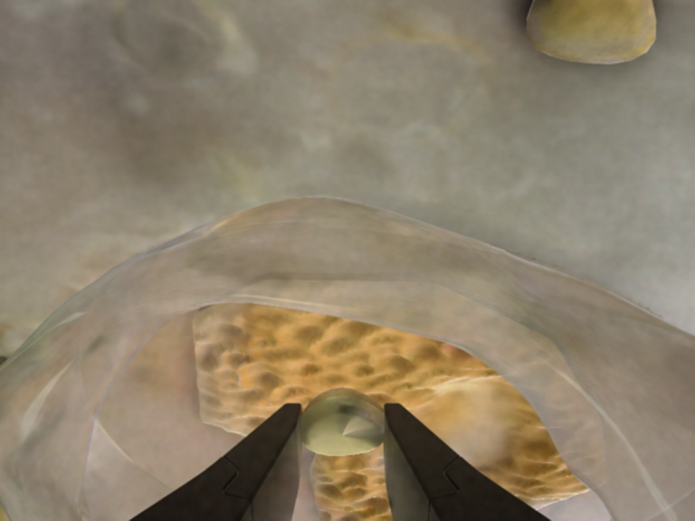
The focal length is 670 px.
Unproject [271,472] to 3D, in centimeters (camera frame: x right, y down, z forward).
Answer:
(-1.4, 4.0, 12.7)

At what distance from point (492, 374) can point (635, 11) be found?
12.9 cm

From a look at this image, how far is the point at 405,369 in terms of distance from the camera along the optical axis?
0.23 m

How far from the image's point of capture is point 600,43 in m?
0.14

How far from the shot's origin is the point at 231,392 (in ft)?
0.81

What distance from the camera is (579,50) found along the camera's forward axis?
0.476 ft

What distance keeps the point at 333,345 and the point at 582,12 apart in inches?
5.05

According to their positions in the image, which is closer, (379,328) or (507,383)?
(379,328)

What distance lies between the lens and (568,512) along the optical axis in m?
0.31

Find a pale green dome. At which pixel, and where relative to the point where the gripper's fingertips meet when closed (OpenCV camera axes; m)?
[339, 413], offset (-0.002, -0.003, -0.013)

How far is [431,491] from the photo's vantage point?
115 mm

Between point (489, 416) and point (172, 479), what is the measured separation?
0.15m

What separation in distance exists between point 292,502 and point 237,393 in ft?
0.34

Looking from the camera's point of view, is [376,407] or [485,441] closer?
[376,407]

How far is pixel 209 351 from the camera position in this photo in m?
0.24

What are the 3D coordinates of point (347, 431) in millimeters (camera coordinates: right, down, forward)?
(0, 40, 160)

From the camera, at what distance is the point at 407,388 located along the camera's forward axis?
0.24 metres

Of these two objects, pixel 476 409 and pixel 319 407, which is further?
pixel 476 409
